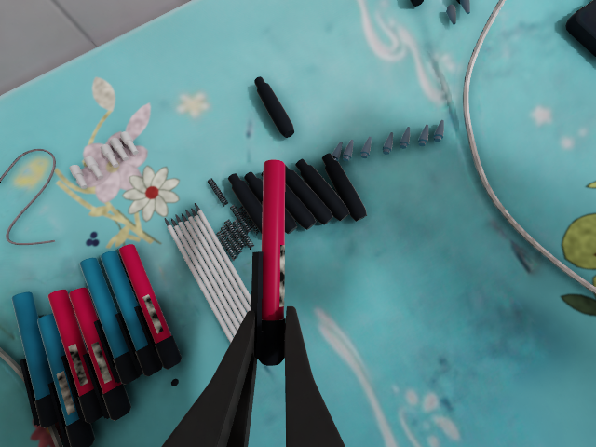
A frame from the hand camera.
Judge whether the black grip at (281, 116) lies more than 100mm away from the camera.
Yes.
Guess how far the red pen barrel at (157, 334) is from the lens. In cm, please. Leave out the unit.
16.8
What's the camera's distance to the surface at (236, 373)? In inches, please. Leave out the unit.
3.2
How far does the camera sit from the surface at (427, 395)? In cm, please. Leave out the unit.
16.6
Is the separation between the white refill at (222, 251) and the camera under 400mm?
Yes.
